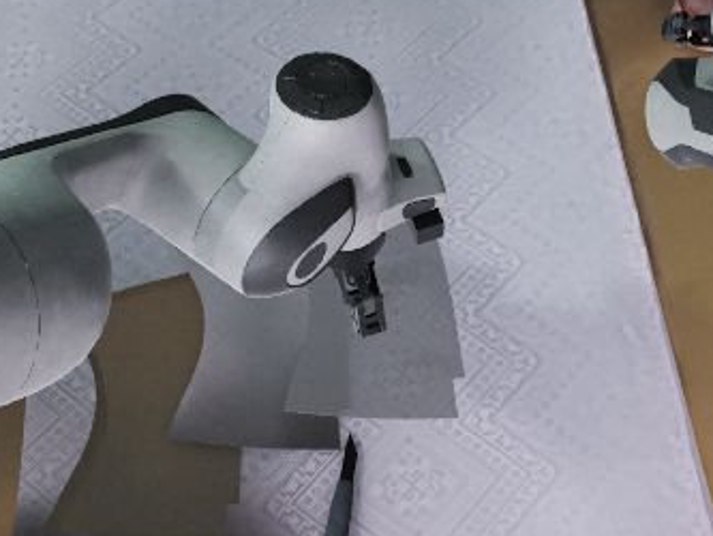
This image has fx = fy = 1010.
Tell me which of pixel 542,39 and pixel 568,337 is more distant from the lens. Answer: pixel 542,39
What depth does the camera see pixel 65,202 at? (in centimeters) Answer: 55.4
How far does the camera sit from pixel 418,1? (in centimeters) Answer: 121.3
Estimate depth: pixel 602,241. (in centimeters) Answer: 105.7
